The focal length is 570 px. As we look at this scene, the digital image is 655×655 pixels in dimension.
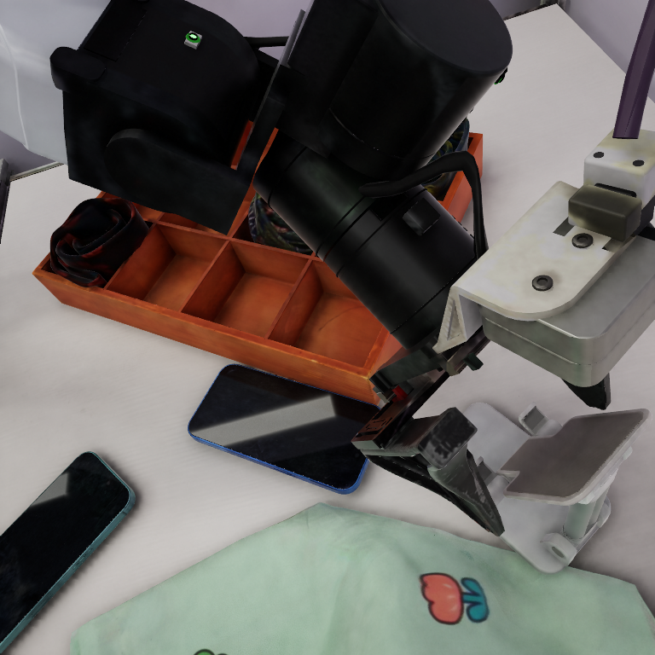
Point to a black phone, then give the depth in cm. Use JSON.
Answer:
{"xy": [26, 553], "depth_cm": 42.3}

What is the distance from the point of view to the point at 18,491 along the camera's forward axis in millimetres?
466

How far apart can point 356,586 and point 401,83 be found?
0.959 ft

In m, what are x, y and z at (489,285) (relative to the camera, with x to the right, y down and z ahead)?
(0.048, -0.012, 0.169)

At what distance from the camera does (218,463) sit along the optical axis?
1.453 ft

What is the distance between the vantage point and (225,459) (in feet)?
1.456

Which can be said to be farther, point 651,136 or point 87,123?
point 87,123

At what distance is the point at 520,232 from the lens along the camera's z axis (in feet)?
0.586

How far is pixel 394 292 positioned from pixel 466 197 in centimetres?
31.2

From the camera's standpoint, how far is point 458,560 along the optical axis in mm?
353

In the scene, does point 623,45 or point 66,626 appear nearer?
point 66,626

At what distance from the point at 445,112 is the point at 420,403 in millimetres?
122

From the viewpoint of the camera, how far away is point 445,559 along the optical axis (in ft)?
1.154

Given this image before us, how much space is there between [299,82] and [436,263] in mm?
88

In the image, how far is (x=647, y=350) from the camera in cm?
42.1

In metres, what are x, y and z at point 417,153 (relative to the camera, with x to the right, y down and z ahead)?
(0.034, -0.065, 0.215)

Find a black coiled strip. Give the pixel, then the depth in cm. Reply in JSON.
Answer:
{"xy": [101, 227], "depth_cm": 54.7}

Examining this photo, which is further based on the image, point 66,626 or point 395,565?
point 66,626

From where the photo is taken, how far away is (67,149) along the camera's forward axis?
0.767ft
